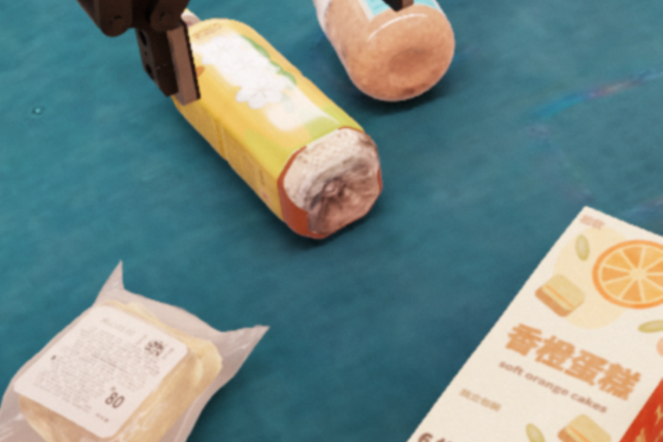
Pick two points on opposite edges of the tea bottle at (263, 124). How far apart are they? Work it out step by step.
Real size: about 6.7 cm
Opposite edges: (228, 160), (309, 79)
Size in pixels = sqrt((309 - 228)^2 + (160 - 79)^2) = 115 px
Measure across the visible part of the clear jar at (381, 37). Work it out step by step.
Real size: about 6.7 cm
Opposite edges: (341, 59), (440, 7)
Size in pixels = sqrt((440 - 341)^2 + (59 - 7)^2) = 112 px
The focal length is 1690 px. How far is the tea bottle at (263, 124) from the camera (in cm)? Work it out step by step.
Distance from the camera = focal length * real size / size in pixels = 1690 * 6.7 / 115 = 98.5 cm
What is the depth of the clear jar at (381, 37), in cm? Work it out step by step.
Distance from the camera = focal length * real size / size in pixels = 1690 * 6.7 / 112 = 101.1 cm
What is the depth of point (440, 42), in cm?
101.5
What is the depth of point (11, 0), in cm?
118.5
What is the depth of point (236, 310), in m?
0.943
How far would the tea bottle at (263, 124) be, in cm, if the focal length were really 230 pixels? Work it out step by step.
Distance from the camera = focal length * real size / size in pixels = 230 * 6.7 / 115 = 13.4 cm
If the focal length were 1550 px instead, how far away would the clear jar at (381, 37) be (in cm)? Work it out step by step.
Distance from the camera = focal length * real size / size in pixels = 1550 * 6.7 / 112 = 92.7 cm
